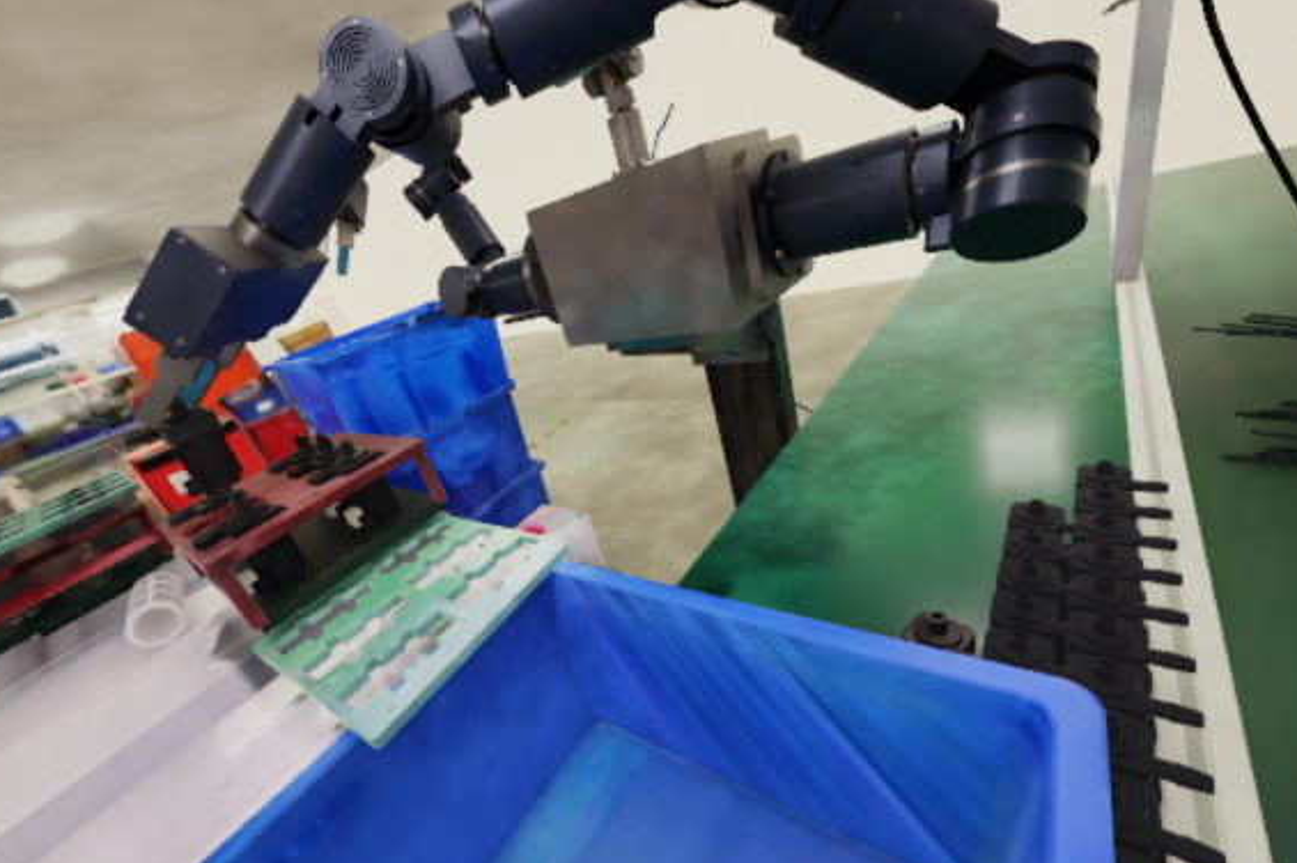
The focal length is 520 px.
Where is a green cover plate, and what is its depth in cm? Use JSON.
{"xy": [391, 643], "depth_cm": 37.8}
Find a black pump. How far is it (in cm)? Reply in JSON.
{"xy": [203, 469], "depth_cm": 44.4}
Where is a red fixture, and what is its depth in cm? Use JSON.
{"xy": [356, 547], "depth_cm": 48.1}
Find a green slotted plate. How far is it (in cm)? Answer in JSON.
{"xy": [40, 517], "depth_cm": 59.0}
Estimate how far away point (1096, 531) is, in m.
0.450
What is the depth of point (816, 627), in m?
0.291
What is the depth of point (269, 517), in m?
0.426
